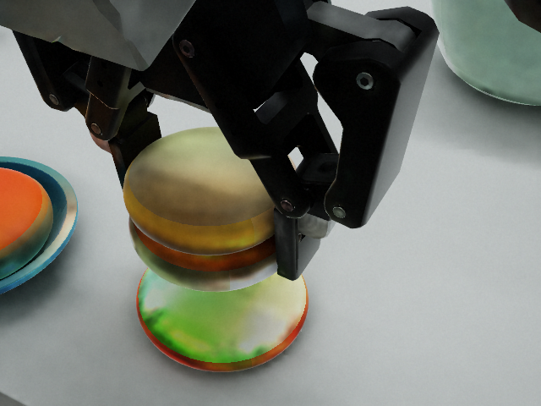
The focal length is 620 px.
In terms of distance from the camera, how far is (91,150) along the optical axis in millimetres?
353

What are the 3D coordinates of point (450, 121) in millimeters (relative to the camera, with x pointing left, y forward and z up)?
(-108, 374, 49)

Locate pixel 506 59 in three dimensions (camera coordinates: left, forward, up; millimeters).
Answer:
(-132, 348, 80)

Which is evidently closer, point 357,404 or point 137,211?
point 137,211

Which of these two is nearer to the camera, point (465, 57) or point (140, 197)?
point (140, 197)

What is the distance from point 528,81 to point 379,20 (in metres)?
0.23

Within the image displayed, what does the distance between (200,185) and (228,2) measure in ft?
0.25

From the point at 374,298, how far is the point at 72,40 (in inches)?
9.21

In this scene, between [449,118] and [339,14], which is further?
[449,118]

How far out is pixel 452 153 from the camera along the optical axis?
35.0 centimetres

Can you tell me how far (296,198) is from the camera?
0.617ft

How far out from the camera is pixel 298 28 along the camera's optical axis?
154 mm

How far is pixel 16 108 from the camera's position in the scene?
38.5 centimetres

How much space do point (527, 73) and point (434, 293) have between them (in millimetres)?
153

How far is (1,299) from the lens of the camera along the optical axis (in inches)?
10.76

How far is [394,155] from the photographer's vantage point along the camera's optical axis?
0.17 meters

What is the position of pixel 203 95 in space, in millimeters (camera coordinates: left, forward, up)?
(19, 173, 30)

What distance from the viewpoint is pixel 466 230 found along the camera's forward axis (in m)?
0.30

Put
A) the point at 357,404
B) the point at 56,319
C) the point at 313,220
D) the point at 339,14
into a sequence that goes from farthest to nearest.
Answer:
the point at 56,319
the point at 357,404
the point at 313,220
the point at 339,14

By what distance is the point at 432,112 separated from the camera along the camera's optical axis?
0.38 meters

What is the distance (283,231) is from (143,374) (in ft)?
0.29

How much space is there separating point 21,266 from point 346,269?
0.14 m

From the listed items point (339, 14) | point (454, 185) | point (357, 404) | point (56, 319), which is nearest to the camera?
point (339, 14)
